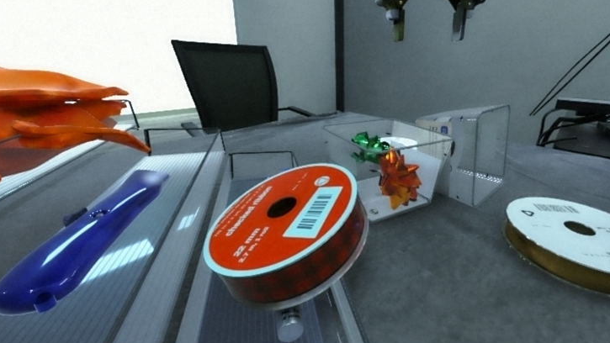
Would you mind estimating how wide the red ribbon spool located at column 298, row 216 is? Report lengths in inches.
3.3 inches
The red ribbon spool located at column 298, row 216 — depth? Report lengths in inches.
5.8 inches
